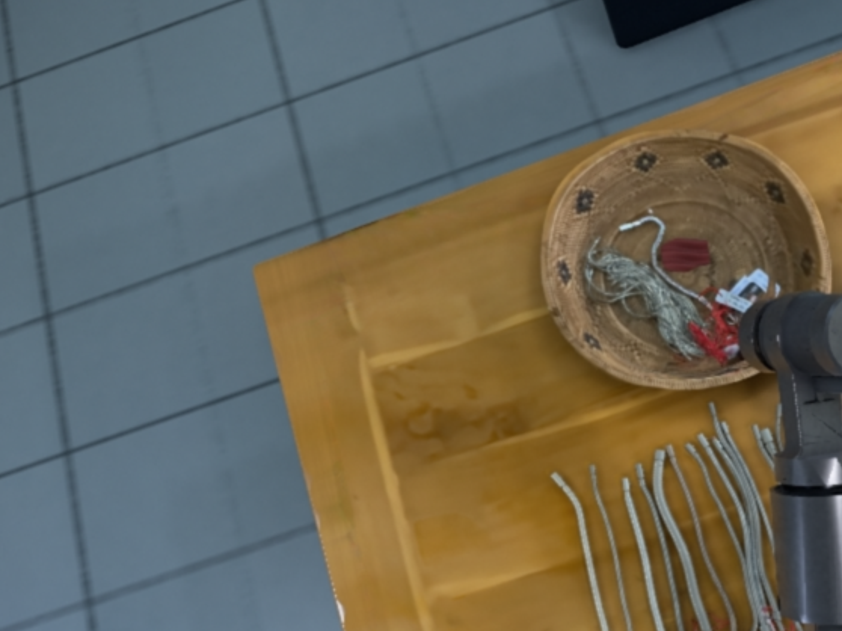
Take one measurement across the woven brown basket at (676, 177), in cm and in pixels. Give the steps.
True size ≈ 29.0 cm
Edge pixels: (540, 259), (829, 259)
Size in the image = 829 - 540 = 289 px
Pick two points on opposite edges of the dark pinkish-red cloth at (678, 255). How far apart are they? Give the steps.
True size ≈ 5.0 cm
Edge pixels: (660, 255), (708, 255)
Size in the image = 708 - 660 = 48 px
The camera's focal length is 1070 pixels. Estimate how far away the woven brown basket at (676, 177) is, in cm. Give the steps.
Distance = focal length * true size / size in the image = 1070 * 29.0 / 289 = 107.4 cm
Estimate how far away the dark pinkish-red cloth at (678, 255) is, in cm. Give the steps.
Distance = focal length * true size / size in the image = 1070 * 5.0 / 48 = 111.5 cm
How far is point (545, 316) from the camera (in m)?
1.15
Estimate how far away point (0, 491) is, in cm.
203.3
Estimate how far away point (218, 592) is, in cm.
189.7
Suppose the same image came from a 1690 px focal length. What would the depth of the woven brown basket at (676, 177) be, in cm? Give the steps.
Distance = focal length * true size / size in the image = 1690 * 29.0 / 289 = 169.6 cm
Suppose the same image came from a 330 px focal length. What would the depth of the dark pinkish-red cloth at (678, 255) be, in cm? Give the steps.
Distance = focal length * true size / size in the image = 330 * 5.0 / 48 = 34.4 cm
